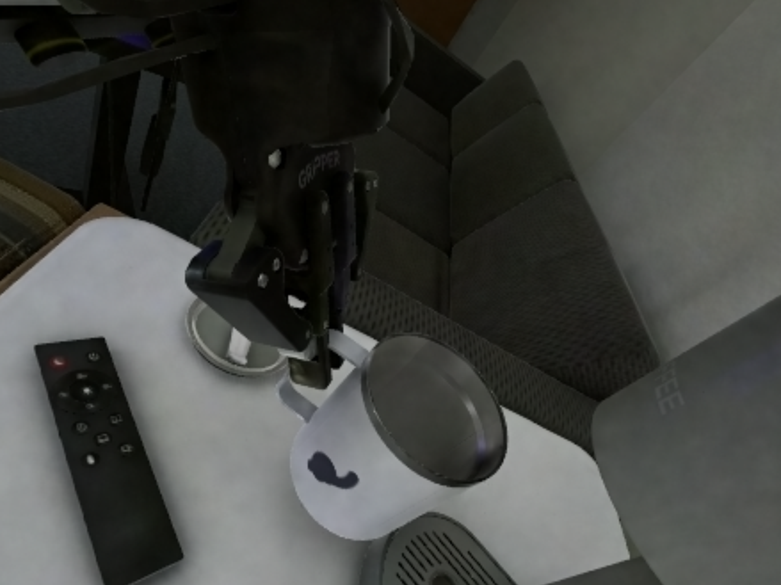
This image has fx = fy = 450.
Tell me how long the black remote control is, end to end. Round it. Answer in a sentence.
The estimated length of the black remote control is 15 centimetres.
Tell me the distance from the viewpoint to the white mug at pixel [372, 456]. Round it. Answer in a sentence.
The distance between the lens and the white mug at pixel [372, 456] is 21 centimetres.
how far apart the white mug at pixel [372, 456] and the black remote control at pixel [132, 557]
Round it. Answer in a sentence.
The white mug at pixel [372, 456] and the black remote control at pixel [132, 557] are 14 centimetres apart.
